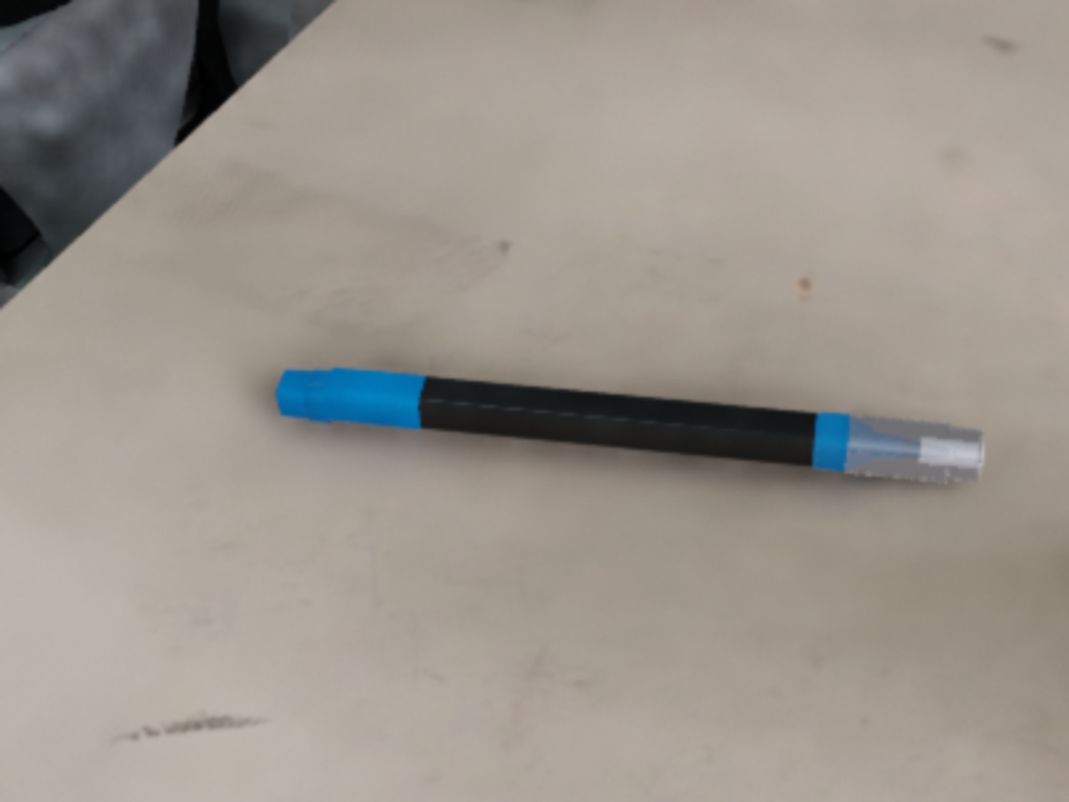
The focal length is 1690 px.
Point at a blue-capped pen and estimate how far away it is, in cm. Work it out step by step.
Location: (493, 411)
Edge pixels: (325, 393), (984, 456)
Size in the image = sqrt((984 - 325)**2 + (456 - 393)**2) = 662 px
Physical size ~ 14.1 cm
Depth = focal length * physical size / size in the image = 1690 * 14.1 / 662 = 36.0 cm
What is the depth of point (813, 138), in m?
0.449
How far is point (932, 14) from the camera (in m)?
0.491
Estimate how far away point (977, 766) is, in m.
0.310
